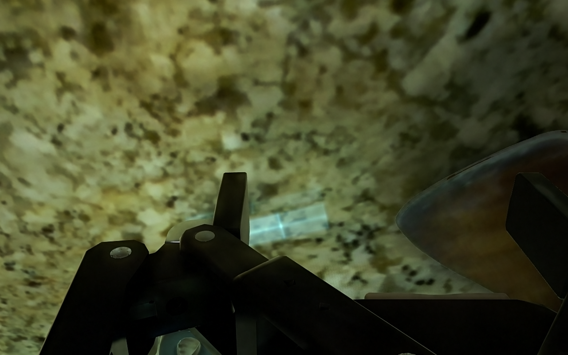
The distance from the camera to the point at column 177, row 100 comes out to 18.5 cm.
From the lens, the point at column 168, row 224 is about 22.0 cm away.
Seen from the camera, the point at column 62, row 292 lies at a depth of 23.9 cm.
